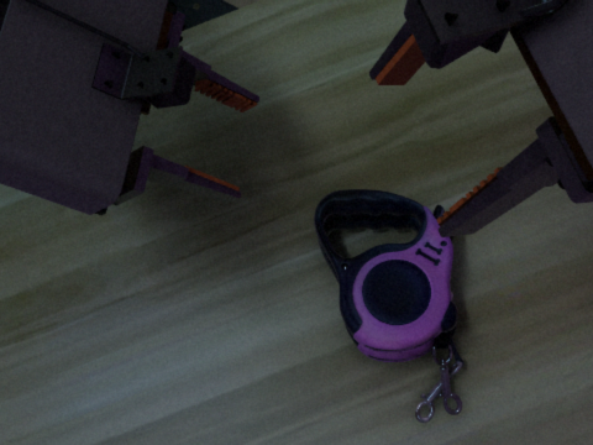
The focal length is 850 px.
- lens-to-pink retractable leash seen at [405, 308] distance (inches): 23.6
- point-to-point distance the pink retractable leash seen at [405, 308]–the point at [42, 349] (inches): 11.6
- depth of the point at [358, 221] (inches): 26.3
- the point at [115, 392] range from camera (inches): 26.1
- depth to the point at [199, 268] (inches): 27.2
- direct distance the point at [358, 221]–the point at [425, 109] (inches): 4.9
